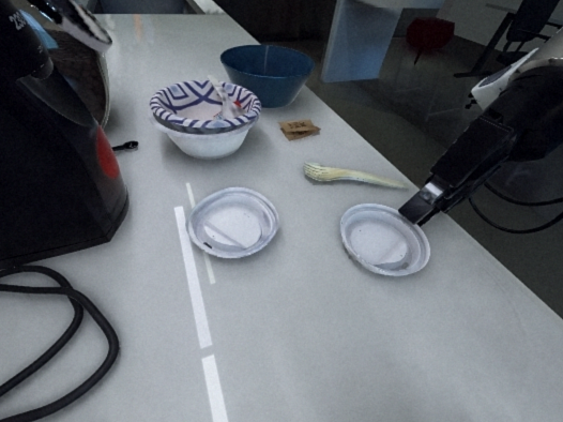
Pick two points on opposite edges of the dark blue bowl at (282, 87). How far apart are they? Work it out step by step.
Actual size ~ 14.3 cm
Edges: (228, 76), (309, 76)
Size in pixels = 309 - 228 = 81 px
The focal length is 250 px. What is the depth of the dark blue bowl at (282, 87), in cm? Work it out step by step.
Depth = focal length * actual size / size in pixels = 250 * 14.3 / 81 = 44.1 cm
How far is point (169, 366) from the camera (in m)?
0.189
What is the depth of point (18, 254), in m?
0.223
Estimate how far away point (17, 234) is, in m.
0.207
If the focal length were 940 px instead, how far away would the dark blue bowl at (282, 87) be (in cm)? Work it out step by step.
Depth = focal length * actual size / size in pixels = 940 * 14.3 / 81 = 166.0 cm
